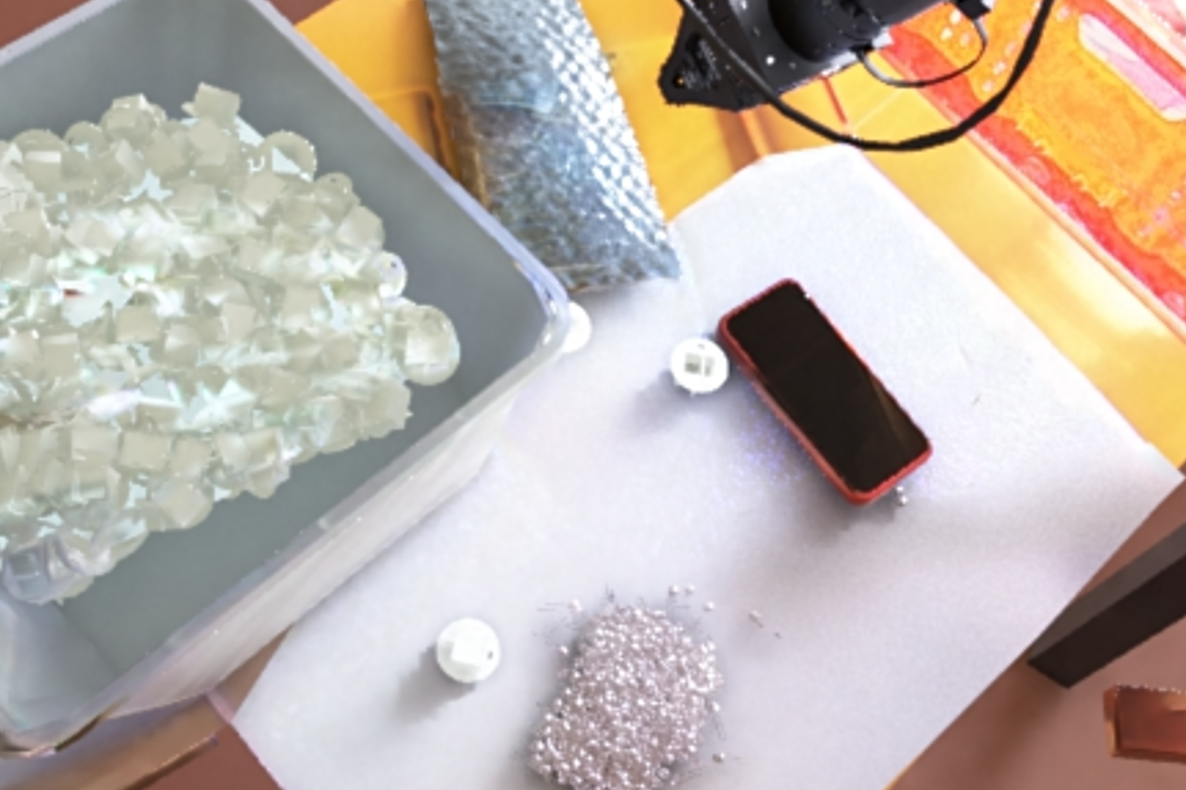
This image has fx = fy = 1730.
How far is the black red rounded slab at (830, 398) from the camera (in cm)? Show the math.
True size ~ 13.9 cm
Edges: (748, 297), (899, 483)
Size in pixels = sqrt((899 - 748)**2 + (483 - 297)**2) = 240 px
Depth = focal length * true size / size in pixels = 1730 * 13.9 / 240 = 100.2 cm
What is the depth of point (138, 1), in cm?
89.6
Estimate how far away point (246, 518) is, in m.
0.899
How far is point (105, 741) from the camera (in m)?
0.836
